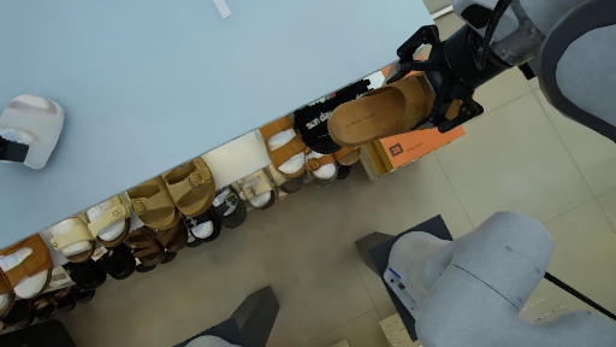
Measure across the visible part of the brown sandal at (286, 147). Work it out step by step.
Real size ≈ 9.0 cm
Edge pixels: (268, 157), (301, 141)
Size in pixels = sqrt((301 - 268)^2 + (157 - 141)^2) = 37 px
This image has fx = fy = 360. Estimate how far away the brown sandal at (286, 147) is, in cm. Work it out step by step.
Depth = focal length * real size / size in pixels = 360 * 9.0 / 37 = 87.6 cm
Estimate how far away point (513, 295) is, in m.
0.497
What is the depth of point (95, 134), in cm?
60.5
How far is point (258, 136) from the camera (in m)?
0.936
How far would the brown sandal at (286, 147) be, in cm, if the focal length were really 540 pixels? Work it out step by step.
Depth = focal length * real size / size in pixels = 540 * 9.0 / 37 = 131.4 cm
